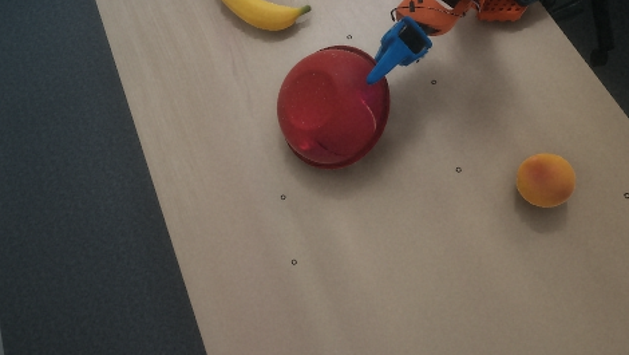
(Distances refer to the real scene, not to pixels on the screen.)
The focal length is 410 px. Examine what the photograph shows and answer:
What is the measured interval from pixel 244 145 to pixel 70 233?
3.631ft

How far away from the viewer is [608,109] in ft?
1.796

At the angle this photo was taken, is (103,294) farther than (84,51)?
No

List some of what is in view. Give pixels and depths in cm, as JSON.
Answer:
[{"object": "red bowl", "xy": [335, 121], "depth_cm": 49.0}, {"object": "yellow peach", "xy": [538, 172], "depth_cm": 48.1}, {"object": "banana", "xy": [248, 7], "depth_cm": 61.6}]

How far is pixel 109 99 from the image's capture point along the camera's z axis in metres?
1.522

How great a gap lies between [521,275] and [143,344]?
3.784 feet

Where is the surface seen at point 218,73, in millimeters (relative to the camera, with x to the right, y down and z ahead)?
(-148, -161, 634)

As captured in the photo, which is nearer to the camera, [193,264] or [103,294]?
[193,264]

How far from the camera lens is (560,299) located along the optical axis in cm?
49.2

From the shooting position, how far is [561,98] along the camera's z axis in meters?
0.559

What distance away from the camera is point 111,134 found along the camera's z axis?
1480 millimetres

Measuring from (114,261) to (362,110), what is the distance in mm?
1171

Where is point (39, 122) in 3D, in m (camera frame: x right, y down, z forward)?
(-1.032, -0.206, 1.532)

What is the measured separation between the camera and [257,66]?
62.9 cm

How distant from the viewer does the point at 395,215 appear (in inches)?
21.34

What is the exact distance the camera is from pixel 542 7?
0.599 m

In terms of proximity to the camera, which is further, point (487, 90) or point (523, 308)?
point (487, 90)

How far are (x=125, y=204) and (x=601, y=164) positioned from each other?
4.386ft
